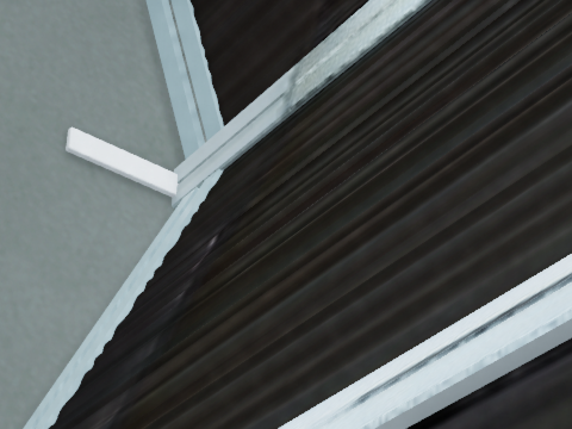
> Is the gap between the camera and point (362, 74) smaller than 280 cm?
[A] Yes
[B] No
[A] Yes
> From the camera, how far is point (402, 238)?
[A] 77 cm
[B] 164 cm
[A] 77 cm
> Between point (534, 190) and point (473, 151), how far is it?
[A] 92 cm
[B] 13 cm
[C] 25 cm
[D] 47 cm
[B] 13 cm
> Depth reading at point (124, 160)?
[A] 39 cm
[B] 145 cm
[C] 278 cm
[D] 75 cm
[B] 145 cm
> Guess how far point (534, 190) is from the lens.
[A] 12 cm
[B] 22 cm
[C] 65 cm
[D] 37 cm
[C] 65 cm
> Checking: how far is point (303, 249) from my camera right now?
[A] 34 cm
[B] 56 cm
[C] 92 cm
[C] 92 cm
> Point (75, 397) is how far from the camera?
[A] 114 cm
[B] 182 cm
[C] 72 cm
[A] 114 cm
